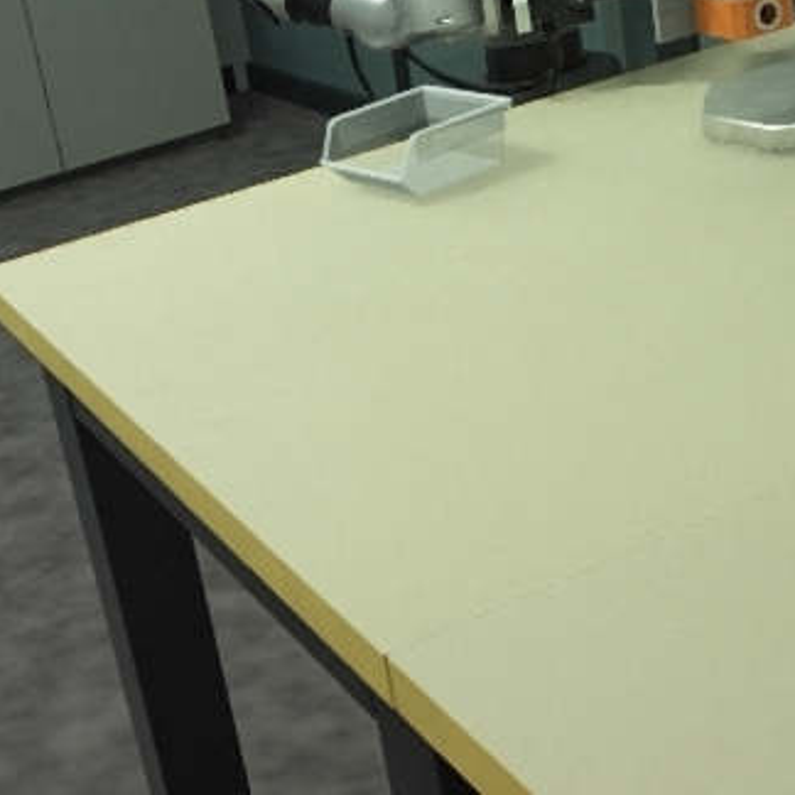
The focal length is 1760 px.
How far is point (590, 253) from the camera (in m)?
1.00
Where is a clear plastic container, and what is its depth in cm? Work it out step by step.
Pixel: (423, 143)
Opposite edges: (326, 127), (505, 153)
Span in pixels = sqrt((505 - 326)**2 + (153 - 127)**2) = 181 px
True span ~ 12.2 cm
Depth = focal length * true span / span in pixels = 1760 * 12.2 / 181 = 118.6 cm
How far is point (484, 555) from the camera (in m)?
0.70
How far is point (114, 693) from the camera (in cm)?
212.7
